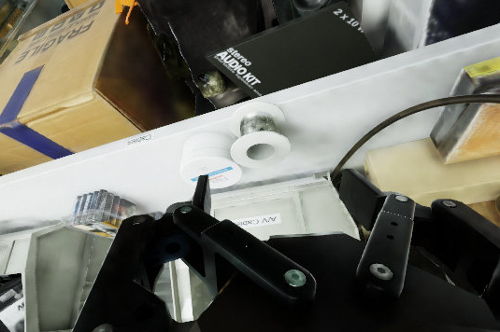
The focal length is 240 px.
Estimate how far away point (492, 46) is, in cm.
17.5
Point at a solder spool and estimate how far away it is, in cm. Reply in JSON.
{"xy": [249, 120], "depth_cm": 21.2}
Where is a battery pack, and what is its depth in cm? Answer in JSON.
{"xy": [112, 210], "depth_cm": 32.9}
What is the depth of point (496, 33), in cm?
17.4
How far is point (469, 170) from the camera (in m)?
0.241
